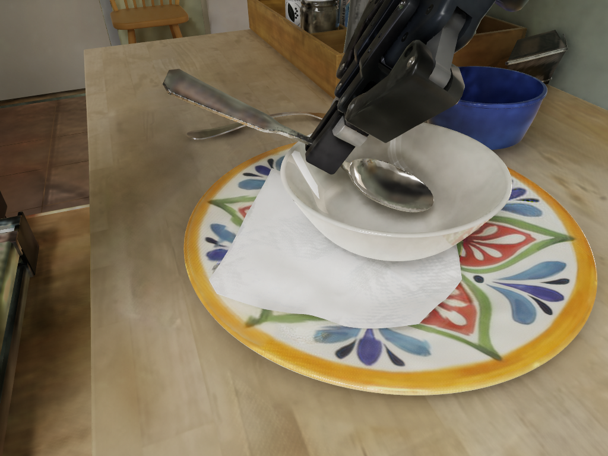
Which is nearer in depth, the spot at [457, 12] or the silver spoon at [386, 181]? the spot at [457, 12]
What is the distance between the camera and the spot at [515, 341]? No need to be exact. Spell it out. twenty-four centimetres
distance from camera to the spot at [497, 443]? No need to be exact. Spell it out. twenty-one centimetres
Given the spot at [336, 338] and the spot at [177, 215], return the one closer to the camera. the spot at [336, 338]
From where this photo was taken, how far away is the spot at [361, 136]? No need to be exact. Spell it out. twenty-six centimetres
